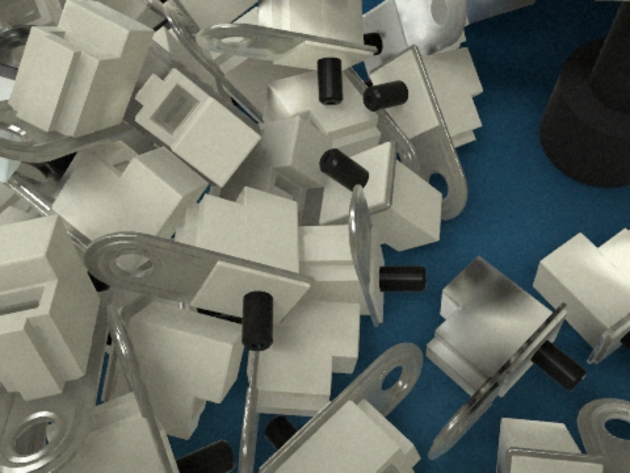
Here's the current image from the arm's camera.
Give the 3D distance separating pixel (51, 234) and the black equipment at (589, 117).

Approx. 4.5 in.

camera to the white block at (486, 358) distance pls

Approx. 5.3 in.

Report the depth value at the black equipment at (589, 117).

Approx. 6.0 in.

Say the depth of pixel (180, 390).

Approx. 5.1 in.

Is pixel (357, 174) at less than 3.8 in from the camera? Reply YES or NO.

NO.

